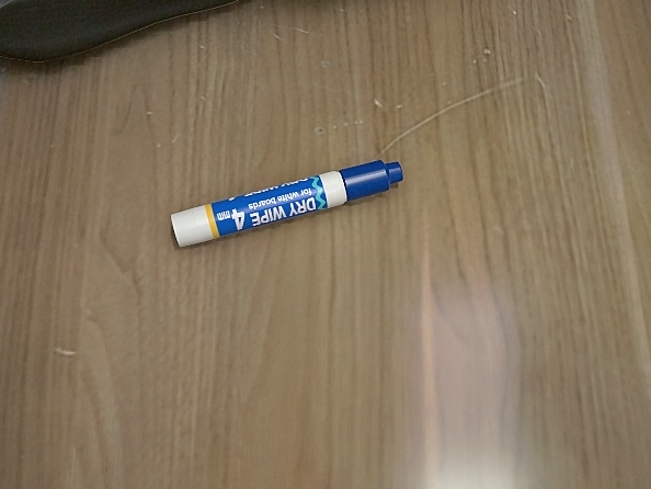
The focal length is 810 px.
Could you work out the distance between point x=448, y=121 and point x=53, y=314? Give it in inches. No need to be exact. Digits only.
=> 9
How far is point x=364, y=378 from where the picture was taken? Give it in inches. No need to be exact. Digits only.
=> 16
Depth of point x=448, y=121 from the viewer? Give it in inches. No need to be exact. Digits only.
=> 18
Tell me the distance from the camera to point x=552, y=77. Give it in inches. No need to be exact. Digits only.
=> 18
Tell me the distance from the camera to point x=330, y=294. Give it in inches. No need to be exact. Digits only.
=> 16
How far does point x=396, y=231 lie from the point of view of this shot? Give it in inches. No need to be exact. Digits only.
=> 17
